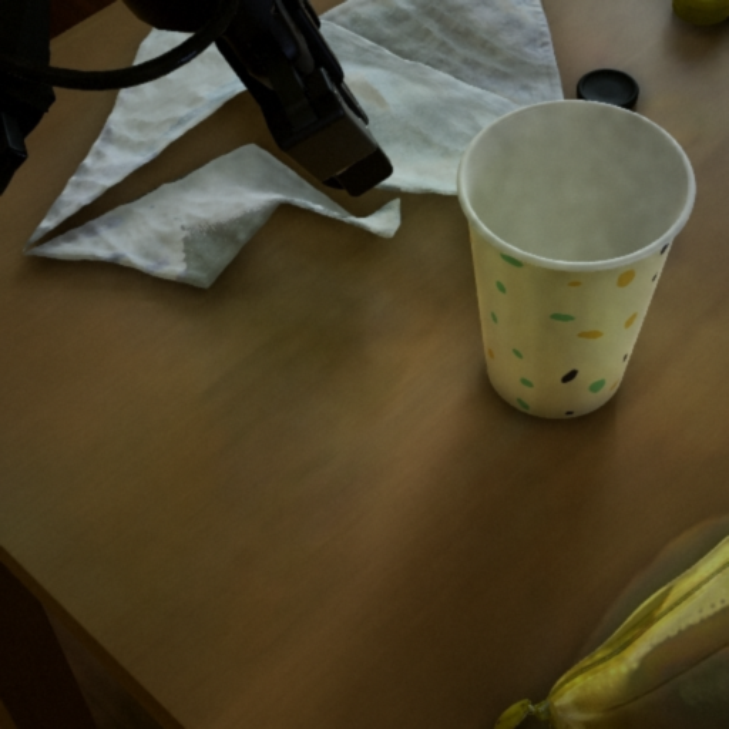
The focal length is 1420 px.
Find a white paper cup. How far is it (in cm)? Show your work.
Location: (588, 227)
Edge pixels: (492, 385), (610, 103)
Span in pixels = √((610 − 492)² + (385 − 103)²) = 306 px
Physical span ≈ 12.8 cm
Depth = focal length × physical span ÷ span in pixels = 1420 × 12.8 ÷ 306 = 59.4 cm
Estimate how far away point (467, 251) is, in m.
0.67
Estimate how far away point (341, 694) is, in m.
0.53
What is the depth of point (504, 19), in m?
0.75
